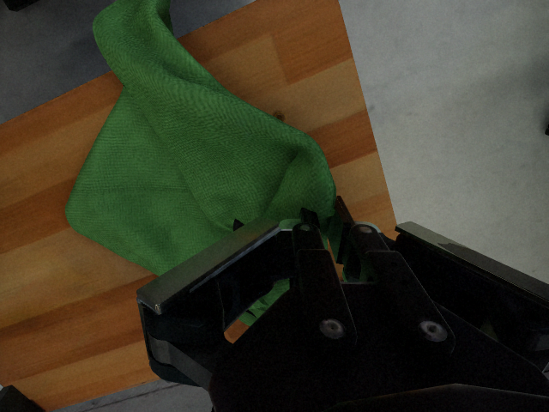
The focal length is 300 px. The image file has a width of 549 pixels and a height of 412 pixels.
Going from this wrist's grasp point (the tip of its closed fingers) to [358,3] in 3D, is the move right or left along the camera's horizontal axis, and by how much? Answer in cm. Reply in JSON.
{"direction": "right", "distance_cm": 15.6}

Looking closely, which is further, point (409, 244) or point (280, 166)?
point (280, 166)

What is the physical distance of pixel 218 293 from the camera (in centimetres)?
9.0

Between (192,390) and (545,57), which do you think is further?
(545,57)

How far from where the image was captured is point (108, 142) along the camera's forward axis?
0.193 metres

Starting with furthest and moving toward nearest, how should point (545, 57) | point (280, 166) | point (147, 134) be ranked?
point (545, 57) → point (147, 134) → point (280, 166)

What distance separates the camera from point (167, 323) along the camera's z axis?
81 millimetres

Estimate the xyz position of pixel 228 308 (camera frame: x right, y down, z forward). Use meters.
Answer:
(-0.017, 0.037, 0.110)

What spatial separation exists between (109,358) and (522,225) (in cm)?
107.3

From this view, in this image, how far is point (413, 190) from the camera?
0.836m

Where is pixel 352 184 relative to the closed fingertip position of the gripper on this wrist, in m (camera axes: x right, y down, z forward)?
(0.030, -0.017, 0.037)

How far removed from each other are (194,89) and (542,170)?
1018 mm

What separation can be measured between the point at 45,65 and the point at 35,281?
0.672 meters

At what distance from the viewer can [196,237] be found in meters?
0.214

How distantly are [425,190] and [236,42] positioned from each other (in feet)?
2.610

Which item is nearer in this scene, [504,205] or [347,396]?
[347,396]

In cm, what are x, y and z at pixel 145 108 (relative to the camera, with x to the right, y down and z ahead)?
(-7.3, -5.5, 17.1)

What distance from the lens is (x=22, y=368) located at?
0.285 metres

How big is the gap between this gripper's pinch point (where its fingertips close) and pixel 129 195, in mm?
129

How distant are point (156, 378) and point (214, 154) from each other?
0.795 ft

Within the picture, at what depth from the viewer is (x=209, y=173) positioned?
188 mm

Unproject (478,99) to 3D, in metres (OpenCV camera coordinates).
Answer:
(0.494, -0.259, 0.736)

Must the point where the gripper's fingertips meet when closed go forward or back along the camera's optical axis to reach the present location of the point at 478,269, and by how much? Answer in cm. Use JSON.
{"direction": "back", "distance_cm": 7.0}

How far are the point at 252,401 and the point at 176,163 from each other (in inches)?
6.21

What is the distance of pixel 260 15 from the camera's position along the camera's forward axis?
0.550ft

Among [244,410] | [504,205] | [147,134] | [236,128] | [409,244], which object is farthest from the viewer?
[504,205]

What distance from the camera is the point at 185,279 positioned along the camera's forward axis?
0.089 metres
